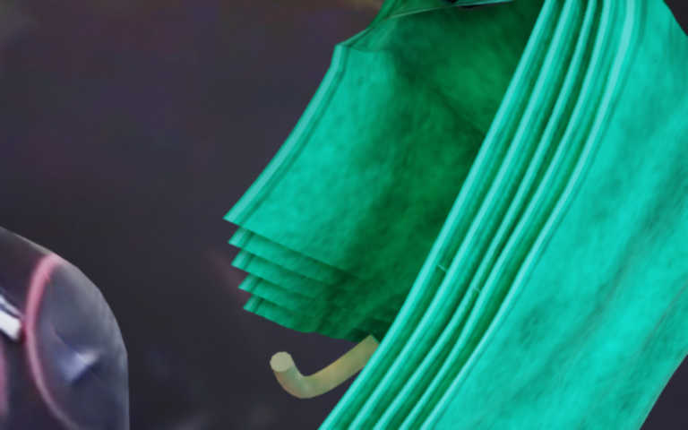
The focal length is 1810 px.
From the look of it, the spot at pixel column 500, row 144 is thirty-three centimetres from the camera.
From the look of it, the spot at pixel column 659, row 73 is thirty-four centimetres from the camera.
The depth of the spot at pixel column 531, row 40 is thirty-two centimetres.
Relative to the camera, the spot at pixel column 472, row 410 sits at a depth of thirty-five centimetres.
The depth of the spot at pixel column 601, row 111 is thirty-three centimetres.
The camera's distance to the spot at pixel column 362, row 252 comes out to thirty-eight centimetres.
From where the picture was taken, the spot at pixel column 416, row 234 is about thirty-nine centimetres away.
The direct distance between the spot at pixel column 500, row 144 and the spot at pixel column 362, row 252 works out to six centimetres.
